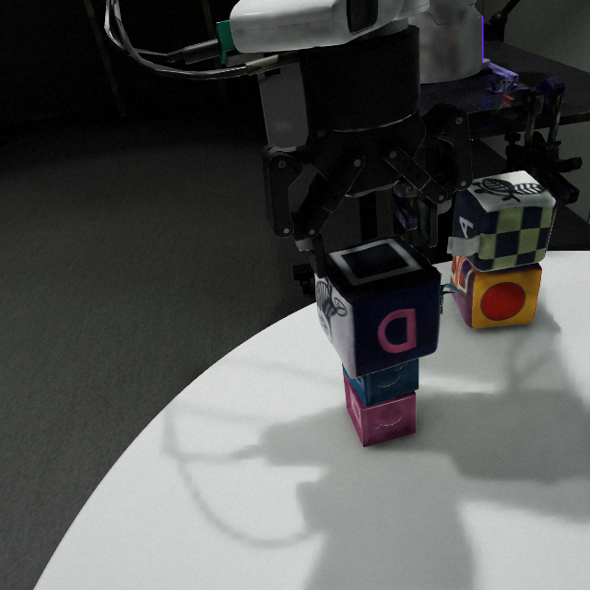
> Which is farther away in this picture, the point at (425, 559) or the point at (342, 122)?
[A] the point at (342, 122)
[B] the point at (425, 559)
[B]
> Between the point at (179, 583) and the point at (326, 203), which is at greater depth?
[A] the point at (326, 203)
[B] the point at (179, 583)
[B]
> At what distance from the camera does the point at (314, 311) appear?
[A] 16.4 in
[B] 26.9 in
[B]
